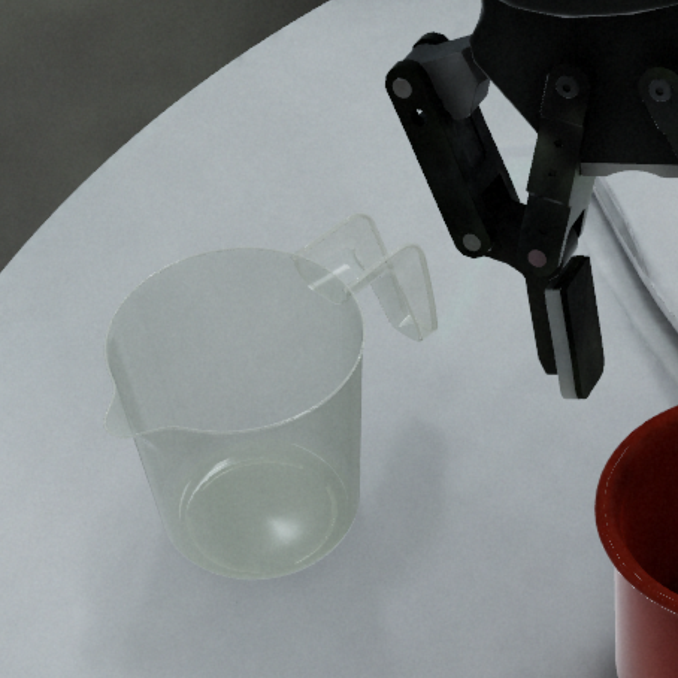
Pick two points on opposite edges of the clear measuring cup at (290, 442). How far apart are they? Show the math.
Real size ≈ 10.5 cm
Endpoints: (240, 246), (320, 559)
Apparent size = √((320 - 240)² + (559 - 246)²) = 323 px
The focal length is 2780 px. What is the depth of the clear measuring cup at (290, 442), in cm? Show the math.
Depth = focal length · real size / apparent size = 2780 · 10.5 / 323 = 90.4 cm
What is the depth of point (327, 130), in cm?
106.3
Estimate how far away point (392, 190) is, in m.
1.04
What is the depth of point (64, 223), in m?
1.03
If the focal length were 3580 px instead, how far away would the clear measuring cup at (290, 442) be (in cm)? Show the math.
Depth = focal length · real size / apparent size = 3580 · 10.5 / 323 = 116.4 cm
